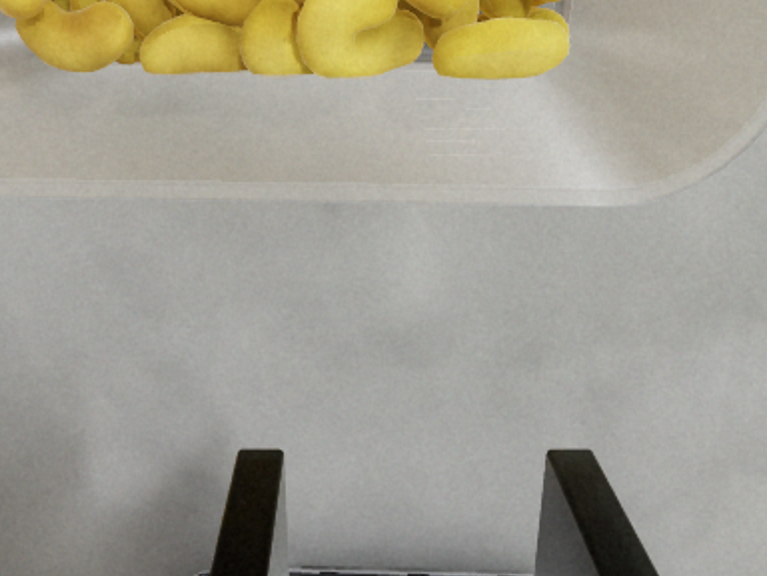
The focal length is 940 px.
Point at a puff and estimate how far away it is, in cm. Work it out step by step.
Position in the image: (170, 51)
Edge pixels: (141, 44), (239, 44)
Span in pixels = 239 - 141 = 98 px
True span ≈ 2.4 cm
Distance from the camera = focal length * true span / span in pixels = 940 * 2.4 / 98 = 23.0 cm
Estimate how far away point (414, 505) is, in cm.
32.6
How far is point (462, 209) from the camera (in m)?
0.283
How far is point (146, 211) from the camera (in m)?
0.285
